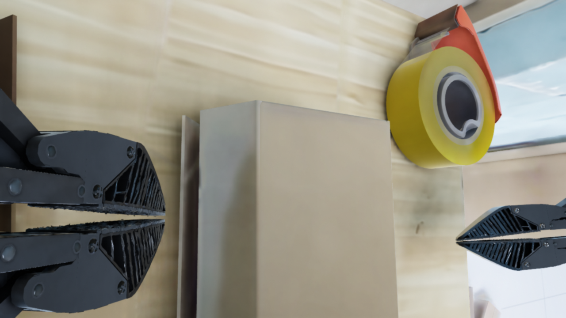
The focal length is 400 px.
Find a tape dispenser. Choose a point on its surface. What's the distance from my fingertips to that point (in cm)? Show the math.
Where the fingertips would meet: at (156, 217), depth ≈ 19.9 cm
Tape dispenser: at (437, 89), depth ≈ 42.0 cm
Forward = object depth − fingertip depth = 42.0 − 19.9 = 22.1 cm
Right of the fingertips ≈ 22.8 cm
Down from the fingertips ≈ -10.3 cm
Distance = √(forward² + right² + down²) = √(22.1² + 22.8² + (-10.3)²) = 33.4 cm
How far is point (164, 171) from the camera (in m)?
0.306
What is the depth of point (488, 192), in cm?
162.9
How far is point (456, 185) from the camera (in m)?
0.498
